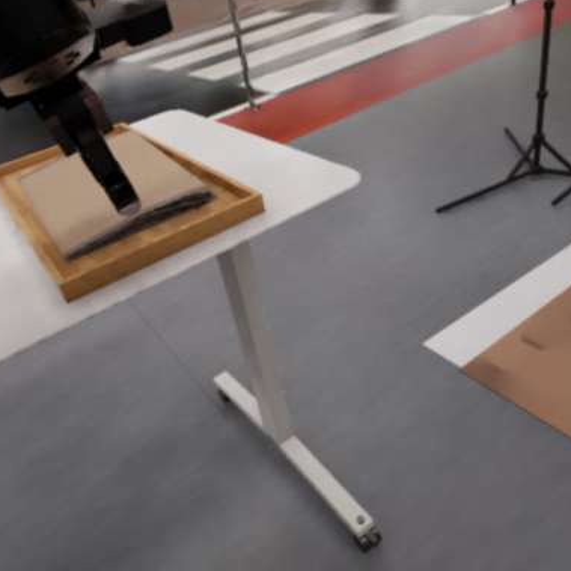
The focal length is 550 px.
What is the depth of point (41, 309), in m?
0.600
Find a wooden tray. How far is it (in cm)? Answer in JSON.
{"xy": [174, 235], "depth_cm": 63.9}
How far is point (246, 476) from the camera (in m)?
1.324
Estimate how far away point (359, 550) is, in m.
1.124
